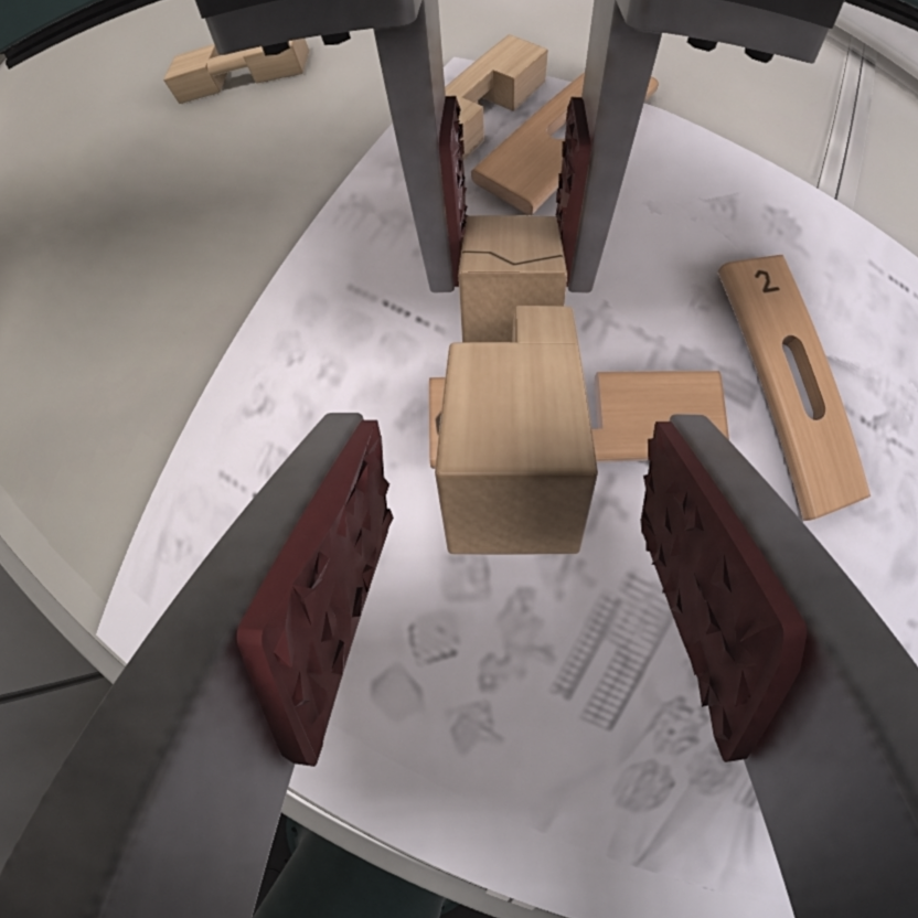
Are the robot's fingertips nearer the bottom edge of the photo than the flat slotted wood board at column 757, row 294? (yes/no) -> Yes.
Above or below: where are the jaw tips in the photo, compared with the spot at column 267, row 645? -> Above.
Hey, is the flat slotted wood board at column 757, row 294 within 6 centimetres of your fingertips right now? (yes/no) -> No.
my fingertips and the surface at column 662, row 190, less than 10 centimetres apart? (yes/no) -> No.
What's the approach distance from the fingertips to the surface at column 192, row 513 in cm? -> 7.5 centimetres.
